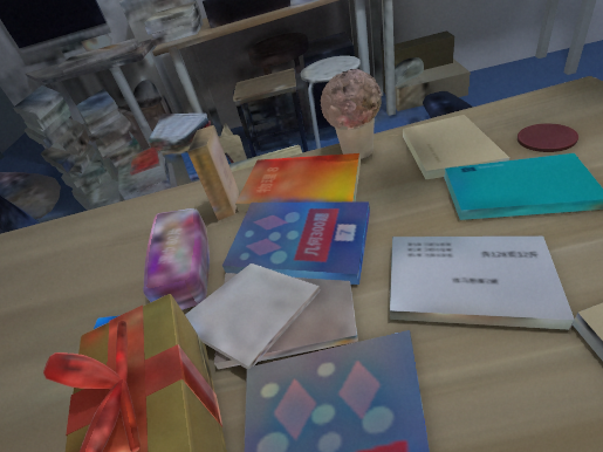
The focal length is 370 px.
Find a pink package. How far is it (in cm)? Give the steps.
Position in the image: (170, 273)
Endpoints: (145, 256), (209, 260)
Size in the image = sqrt((209 - 145)^2 + (260 - 256)^2) = 64 px
True size: about 10.6 cm
Depth = focal length * true size / size in the image = 370 * 10.6 / 64 = 61.3 cm
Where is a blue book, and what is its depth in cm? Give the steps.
Position in the image: (333, 226)
Endpoints: (237, 231), (365, 243)
Size in the image = sqrt((365 - 237)^2 + (243 - 231)^2) = 129 px
True size: about 22.6 cm
Depth = focal length * true size / size in the image = 370 * 22.6 / 129 = 64.8 cm
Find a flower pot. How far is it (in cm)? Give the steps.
Position in the image: (348, 95)
Endpoints: (342, 152), (356, 69)
Size in the image = sqrt((356 - 342)^2 + (152 - 69)^2) = 84 px
True size: about 16.4 cm
Depth = focal length * true size / size in the image = 370 * 16.4 / 84 = 72.2 cm
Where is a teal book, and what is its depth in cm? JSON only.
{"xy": [484, 192], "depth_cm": 59.3}
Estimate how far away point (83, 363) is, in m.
0.351
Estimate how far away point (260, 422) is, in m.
0.412
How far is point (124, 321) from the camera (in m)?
0.424
